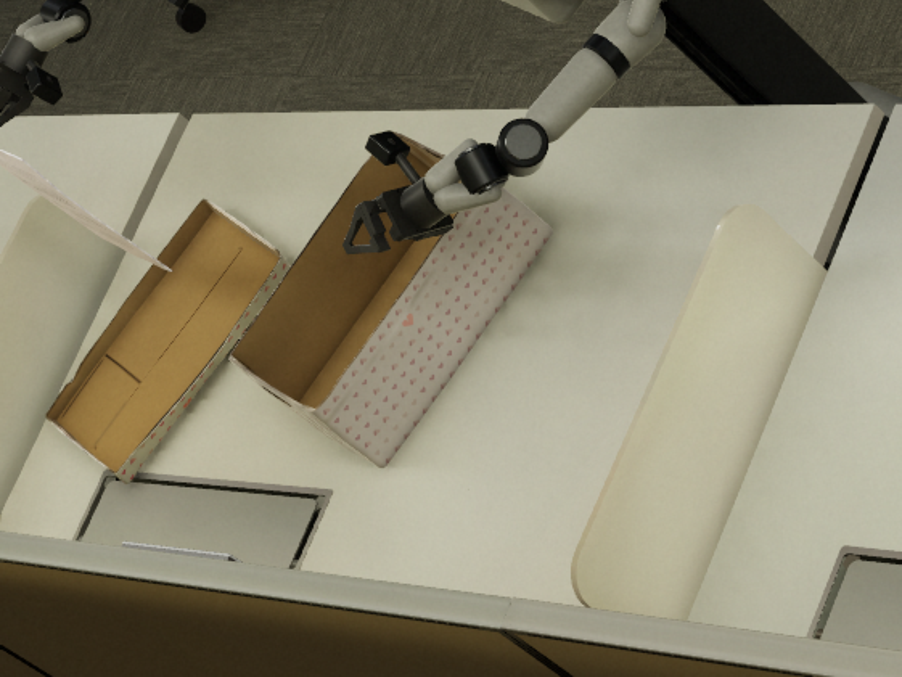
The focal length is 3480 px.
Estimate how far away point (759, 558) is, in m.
4.14
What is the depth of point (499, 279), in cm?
465.6
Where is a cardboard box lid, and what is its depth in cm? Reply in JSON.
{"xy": [137, 351], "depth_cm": 512.3}
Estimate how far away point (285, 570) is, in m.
4.25
